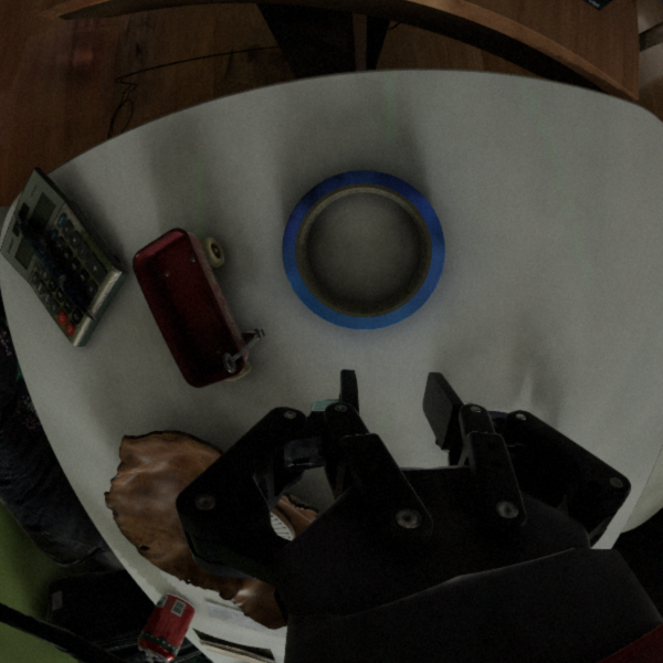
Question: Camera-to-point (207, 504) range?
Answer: 7.0 centimeters

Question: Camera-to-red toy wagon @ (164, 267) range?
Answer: 20.7 centimeters

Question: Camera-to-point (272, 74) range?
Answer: 77.4 centimeters

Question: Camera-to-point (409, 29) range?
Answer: 69.3 centimeters

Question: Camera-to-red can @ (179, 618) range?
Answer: 35.9 centimeters

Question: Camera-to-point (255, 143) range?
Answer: 20.1 centimeters

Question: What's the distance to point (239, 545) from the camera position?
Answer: 6.8 centimeters

